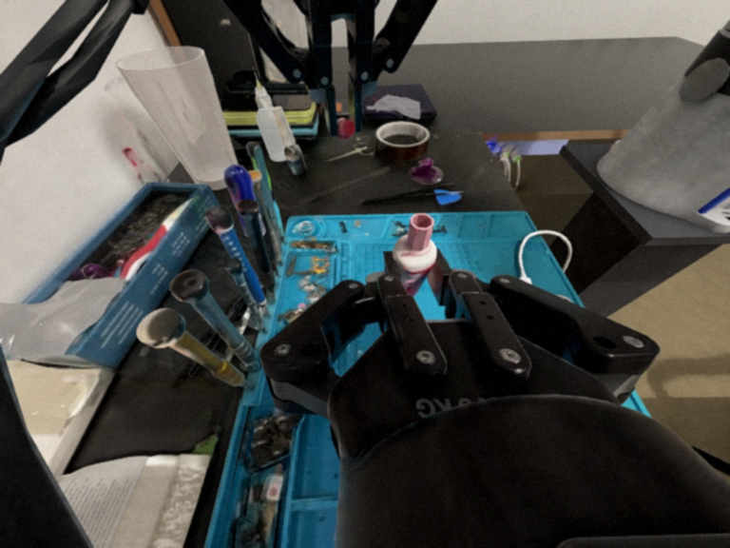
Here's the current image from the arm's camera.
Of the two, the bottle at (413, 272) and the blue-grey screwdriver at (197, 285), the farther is the bottle.
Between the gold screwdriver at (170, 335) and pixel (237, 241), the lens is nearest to the gold screwdriver at (170, 335).
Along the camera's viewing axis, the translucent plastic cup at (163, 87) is 25 cm out.
